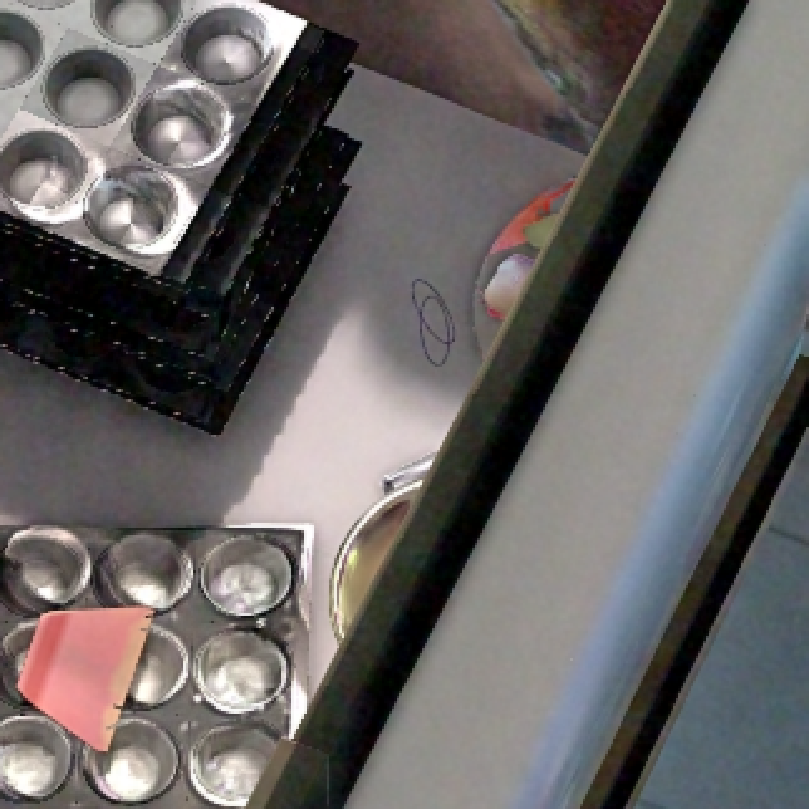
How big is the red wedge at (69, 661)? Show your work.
Physical span ≈ 8.3 cm
Edges: (30, 648), (130, 681)
Span in the image = √((130 - 30)² + (681 - 648)²) = 105 px
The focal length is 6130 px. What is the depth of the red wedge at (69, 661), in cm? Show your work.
Distance = focal length × physical span / span in the image = 6130 × 8.3 / 105 = 484.6 cm
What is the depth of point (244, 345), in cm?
488.1
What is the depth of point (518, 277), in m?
4.95
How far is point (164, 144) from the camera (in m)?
4.77
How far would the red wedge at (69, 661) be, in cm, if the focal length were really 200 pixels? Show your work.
Distance = focal length × physical span / span in the image = 200 × 8.3 / 105 = 15.8 cm
